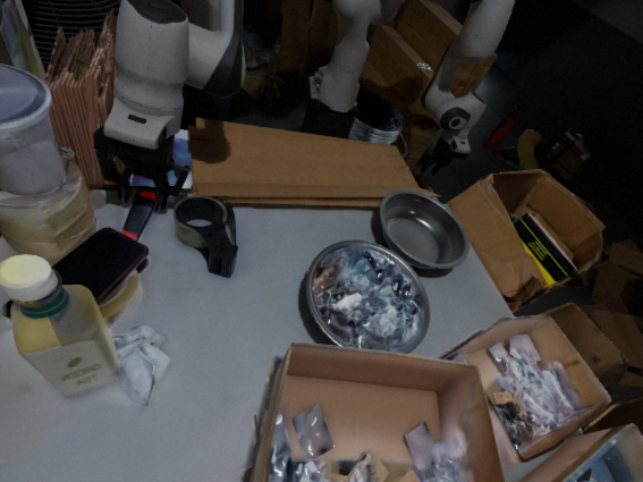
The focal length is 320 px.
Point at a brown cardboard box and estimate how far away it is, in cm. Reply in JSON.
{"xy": [234, 154], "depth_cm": 84.4}
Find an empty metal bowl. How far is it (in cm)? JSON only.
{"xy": [415, 227], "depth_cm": 91.0}
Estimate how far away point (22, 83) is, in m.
0.371
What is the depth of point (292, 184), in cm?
85.8
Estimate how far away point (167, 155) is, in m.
0.488
